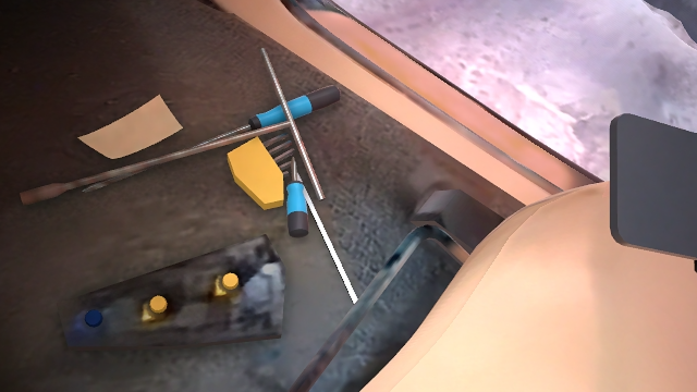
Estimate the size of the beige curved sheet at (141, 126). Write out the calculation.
Actual size ≈ 8.6 cm
Edges: (97, 150), (170, 112)
Size in pixels = sqrt((170 - 97)^2 + (150 - 112)^2) = 82 px
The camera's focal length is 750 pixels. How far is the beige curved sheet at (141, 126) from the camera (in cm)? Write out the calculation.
Distance = focal length * actual size / size in pixels = 750 * 8.6 / 82 = 78.7 cm
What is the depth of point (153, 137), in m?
0.766
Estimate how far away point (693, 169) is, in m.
0.388
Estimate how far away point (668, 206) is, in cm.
37.7
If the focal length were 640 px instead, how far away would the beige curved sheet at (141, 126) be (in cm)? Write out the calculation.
Distance = focal length * actual size / size in pixels = 640 * 8.6 / 82 = 67.1 cm
